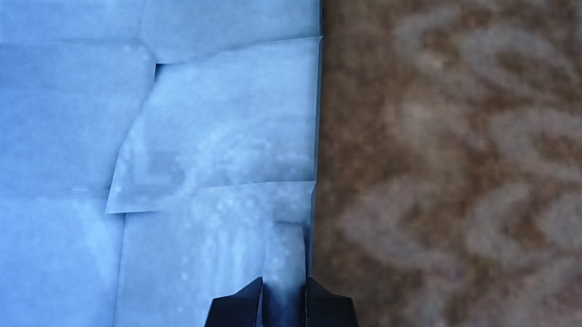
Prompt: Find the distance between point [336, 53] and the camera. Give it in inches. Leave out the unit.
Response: 12.1

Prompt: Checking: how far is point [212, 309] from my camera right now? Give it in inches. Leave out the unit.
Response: 6.2

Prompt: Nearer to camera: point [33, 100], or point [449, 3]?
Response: point [33, 100]

